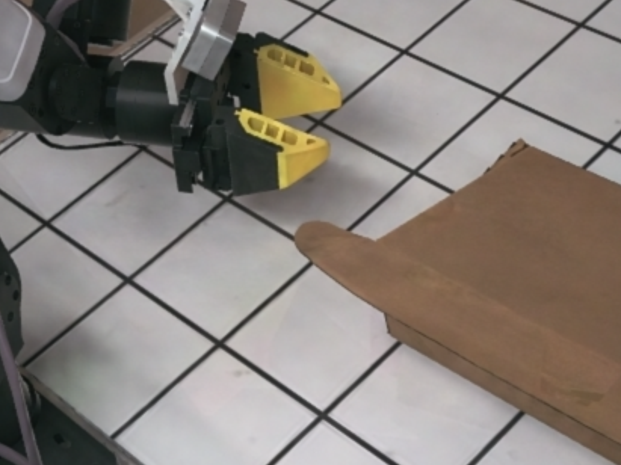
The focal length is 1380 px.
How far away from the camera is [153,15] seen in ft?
4.263

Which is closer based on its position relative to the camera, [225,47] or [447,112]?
[225,47]

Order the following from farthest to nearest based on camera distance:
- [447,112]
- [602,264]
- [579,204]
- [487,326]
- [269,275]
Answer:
1. [447,112]
2. [269,275]
3. [579,204]
4. [602,264]
5. [487,326]

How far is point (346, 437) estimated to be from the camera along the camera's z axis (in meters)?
0.869

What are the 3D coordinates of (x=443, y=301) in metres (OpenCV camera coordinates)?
(0.077, 0.040, 0.798)

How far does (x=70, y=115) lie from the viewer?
0.874 metres

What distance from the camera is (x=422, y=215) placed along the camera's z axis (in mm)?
872

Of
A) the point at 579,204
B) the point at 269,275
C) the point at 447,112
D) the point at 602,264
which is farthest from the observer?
the point at 447,112

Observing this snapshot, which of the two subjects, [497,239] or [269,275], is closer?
[497,239]

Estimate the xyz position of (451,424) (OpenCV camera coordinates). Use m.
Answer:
(0.088, 0.120, 0.861)

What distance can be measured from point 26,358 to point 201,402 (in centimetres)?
14.1

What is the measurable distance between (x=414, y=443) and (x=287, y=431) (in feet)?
0.272

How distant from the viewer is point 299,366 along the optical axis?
0.916 metres

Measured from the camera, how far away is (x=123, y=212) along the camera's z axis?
1.052 metres

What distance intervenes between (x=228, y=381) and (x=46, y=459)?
0.130 metres

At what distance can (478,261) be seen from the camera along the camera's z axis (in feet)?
2.720

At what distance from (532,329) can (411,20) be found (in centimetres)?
44.0

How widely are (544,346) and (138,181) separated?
41.9cm

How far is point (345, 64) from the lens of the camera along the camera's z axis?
1125 mm

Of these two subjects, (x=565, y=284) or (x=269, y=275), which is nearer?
(x=565, y=284)

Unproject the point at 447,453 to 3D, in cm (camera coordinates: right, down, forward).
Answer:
(8.4, 13.6, 84.6)

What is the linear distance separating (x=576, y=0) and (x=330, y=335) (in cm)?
38.2

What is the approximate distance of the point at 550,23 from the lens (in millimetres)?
1112
